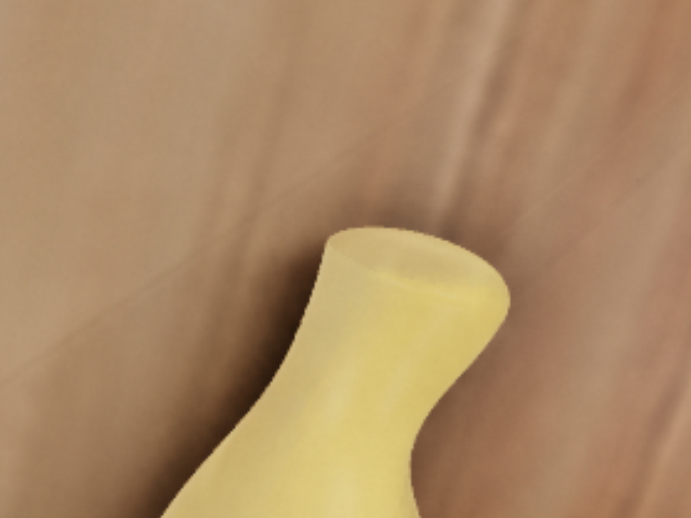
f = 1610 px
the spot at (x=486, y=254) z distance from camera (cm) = 9.9
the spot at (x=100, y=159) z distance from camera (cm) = 9.5
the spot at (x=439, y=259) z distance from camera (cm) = 8.9
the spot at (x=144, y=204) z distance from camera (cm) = 9.6
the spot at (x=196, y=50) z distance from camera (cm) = 9.3
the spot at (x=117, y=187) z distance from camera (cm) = 9.5
